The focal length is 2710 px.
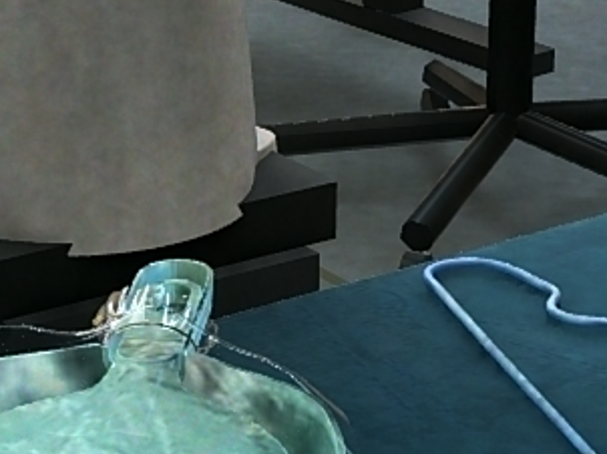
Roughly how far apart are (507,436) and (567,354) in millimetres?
76

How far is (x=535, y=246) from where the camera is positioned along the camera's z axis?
1.091 meters

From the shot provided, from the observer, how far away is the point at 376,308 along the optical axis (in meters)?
1.029

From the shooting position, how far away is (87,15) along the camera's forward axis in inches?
39.83

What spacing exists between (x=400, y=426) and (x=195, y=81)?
0.185 meters

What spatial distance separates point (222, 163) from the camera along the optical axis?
3.481 ft

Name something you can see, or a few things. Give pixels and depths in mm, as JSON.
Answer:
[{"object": "green dustpan", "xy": [195, 450], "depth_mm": 838}]

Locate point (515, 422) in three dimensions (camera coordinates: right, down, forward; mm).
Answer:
(73, 68, 934)

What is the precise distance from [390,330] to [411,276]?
55 millimetres

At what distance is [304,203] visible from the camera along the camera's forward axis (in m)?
1.088

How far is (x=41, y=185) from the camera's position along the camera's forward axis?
3.367 ft

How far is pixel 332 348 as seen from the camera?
99.3 cm

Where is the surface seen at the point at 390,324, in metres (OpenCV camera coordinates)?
(0.033, 0.036, 1.014)

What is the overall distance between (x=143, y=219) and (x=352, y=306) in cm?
8.6

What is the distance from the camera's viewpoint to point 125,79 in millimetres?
1022
